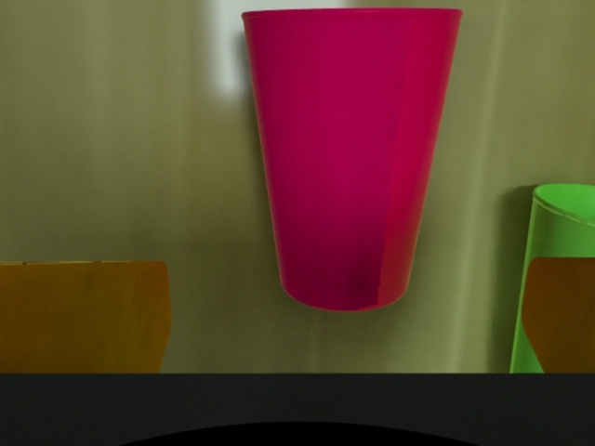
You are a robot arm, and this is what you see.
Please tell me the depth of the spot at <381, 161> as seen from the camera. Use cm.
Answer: 13.7
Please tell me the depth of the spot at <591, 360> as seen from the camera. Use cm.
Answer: 8.2
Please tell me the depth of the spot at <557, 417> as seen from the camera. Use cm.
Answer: 1.7
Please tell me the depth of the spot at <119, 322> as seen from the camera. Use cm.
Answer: 7.7
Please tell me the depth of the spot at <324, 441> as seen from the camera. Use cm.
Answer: 2.1
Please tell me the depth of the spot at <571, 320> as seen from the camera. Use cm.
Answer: 8.8
